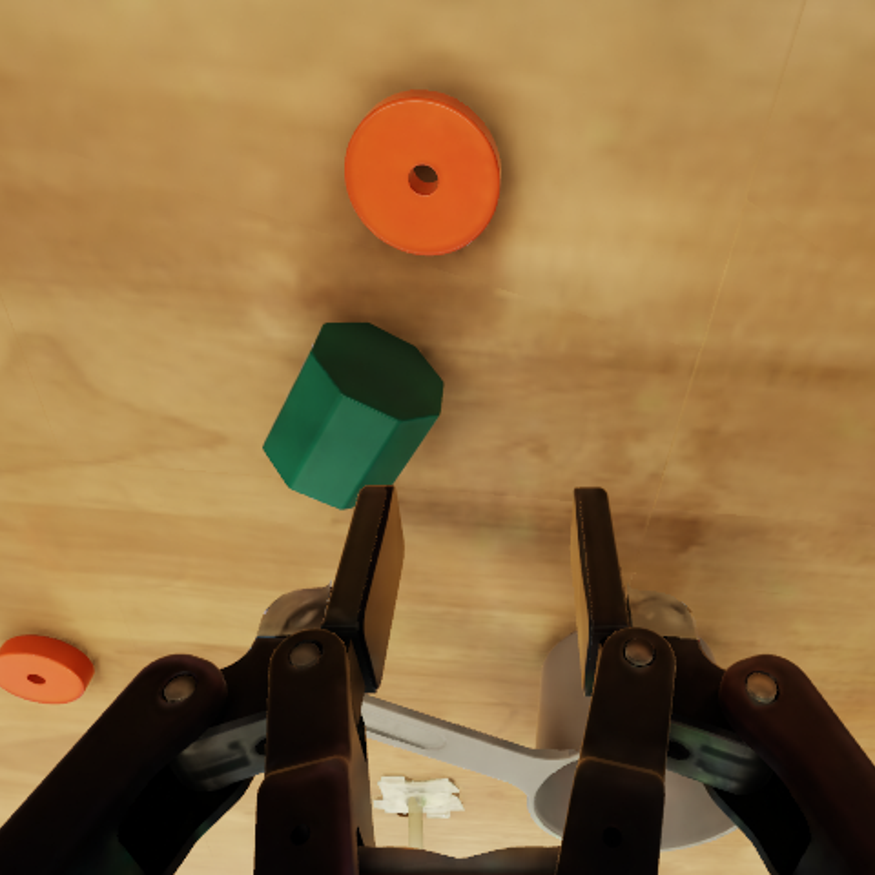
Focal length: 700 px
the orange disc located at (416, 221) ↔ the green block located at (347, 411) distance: 50 mm
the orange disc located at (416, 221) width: 37 mm
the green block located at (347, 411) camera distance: 177 mm
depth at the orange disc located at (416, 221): 175 mm
